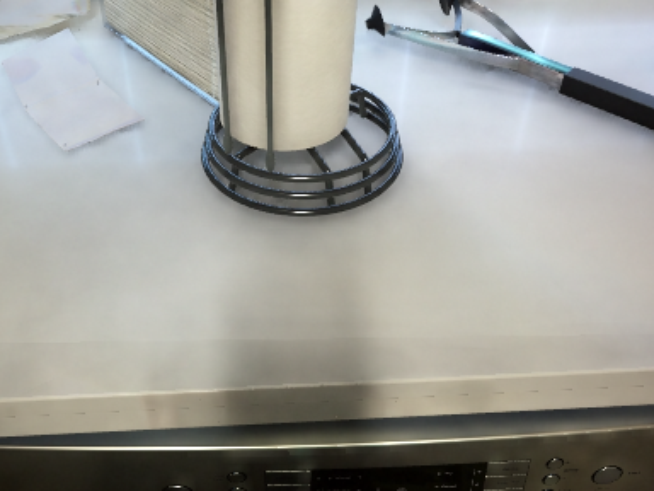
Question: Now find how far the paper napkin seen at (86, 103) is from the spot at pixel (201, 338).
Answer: Somewhere around 31.5 centimeters.

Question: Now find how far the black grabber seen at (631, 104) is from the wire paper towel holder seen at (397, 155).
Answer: Somewhere around 22.7 centimeters.

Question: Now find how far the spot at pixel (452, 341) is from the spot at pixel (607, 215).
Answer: Somewhere around 19.0 centimeters.

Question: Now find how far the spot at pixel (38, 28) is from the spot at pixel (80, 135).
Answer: Somewhere around 21.5 centimeters.

